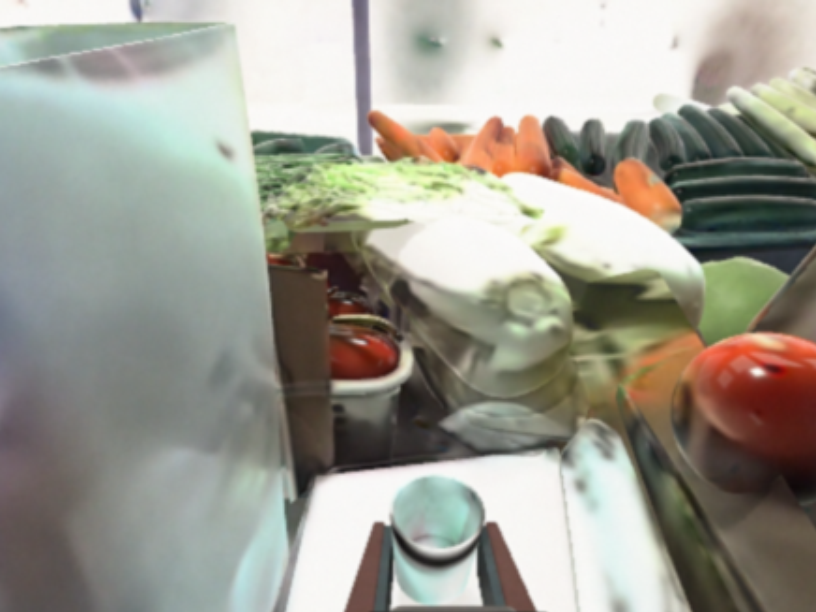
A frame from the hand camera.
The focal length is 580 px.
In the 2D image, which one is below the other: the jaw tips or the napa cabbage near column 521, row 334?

the jaw tips

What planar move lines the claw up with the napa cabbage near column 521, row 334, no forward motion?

right: 0.044m, up: 0.070m

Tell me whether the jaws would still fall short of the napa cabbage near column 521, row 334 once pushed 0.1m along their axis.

no

